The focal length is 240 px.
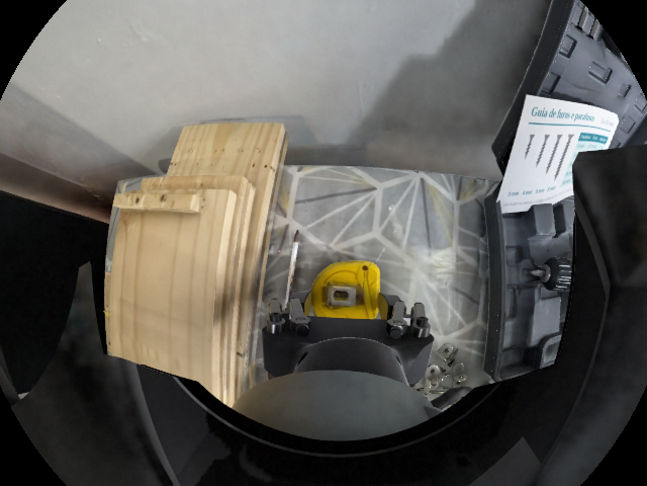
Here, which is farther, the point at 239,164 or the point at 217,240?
the point at 239,164

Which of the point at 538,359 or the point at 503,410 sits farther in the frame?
the point at 538,359

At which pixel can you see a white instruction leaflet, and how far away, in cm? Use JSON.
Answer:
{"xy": [553, 137], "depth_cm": 14.3}

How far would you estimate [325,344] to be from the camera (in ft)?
0.299

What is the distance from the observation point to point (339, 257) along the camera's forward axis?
247 mm

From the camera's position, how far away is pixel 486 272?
0.766 ft

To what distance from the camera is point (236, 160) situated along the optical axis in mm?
241

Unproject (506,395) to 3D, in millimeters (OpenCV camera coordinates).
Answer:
(12, 10, 11)

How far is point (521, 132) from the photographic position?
14.3 cm

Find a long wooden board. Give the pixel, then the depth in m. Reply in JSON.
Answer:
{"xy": [194, 157], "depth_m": 0.247}

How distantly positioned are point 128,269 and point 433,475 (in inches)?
10.29

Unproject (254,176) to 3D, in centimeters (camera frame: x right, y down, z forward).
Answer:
(-7.1, -6.8, 23.7)

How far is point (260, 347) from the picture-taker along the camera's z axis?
0.789 ft

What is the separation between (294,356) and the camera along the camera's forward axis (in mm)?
102

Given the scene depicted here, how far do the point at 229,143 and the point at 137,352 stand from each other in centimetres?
24.3

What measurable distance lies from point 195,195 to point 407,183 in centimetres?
21.2

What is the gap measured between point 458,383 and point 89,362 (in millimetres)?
312

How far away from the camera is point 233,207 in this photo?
0.630 ft

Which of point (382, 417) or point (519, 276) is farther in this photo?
point (519, 276)
